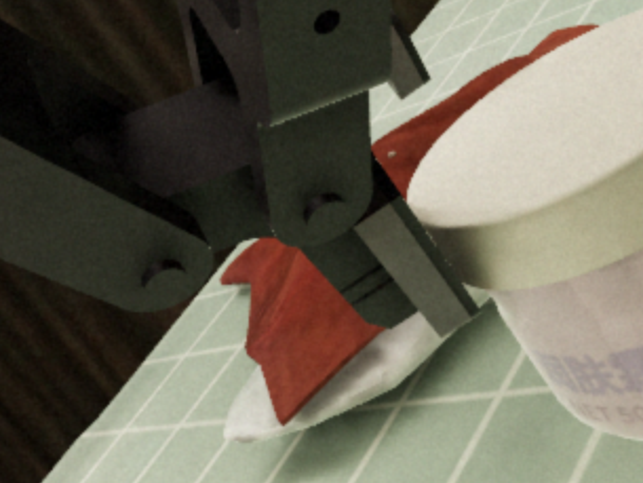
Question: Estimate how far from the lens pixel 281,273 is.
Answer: Looks like 45.9 cm.

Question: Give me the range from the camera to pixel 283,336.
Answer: Maybe 36.1 cm.

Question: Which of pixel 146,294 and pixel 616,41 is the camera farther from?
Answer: That's pixel 616,41.

